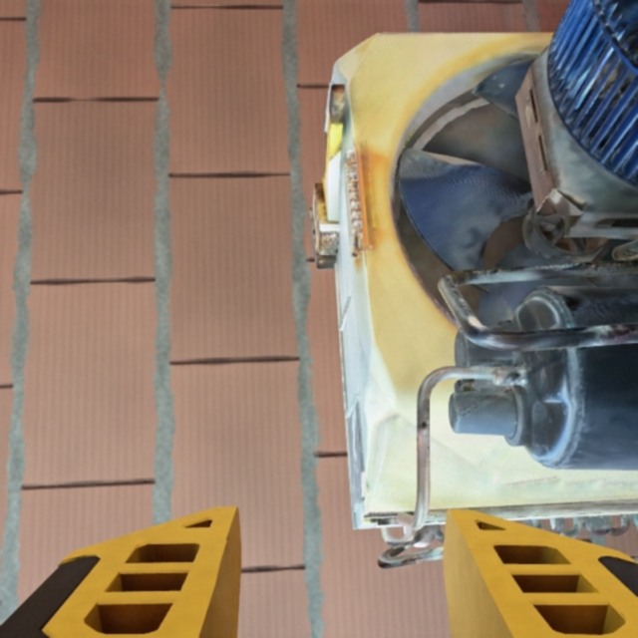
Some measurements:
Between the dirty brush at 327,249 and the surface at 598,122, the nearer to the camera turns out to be the surface at 598,122.
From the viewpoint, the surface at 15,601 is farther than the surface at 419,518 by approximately 57.4 centimetres.
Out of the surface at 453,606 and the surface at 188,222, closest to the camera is the surface at 453,606.
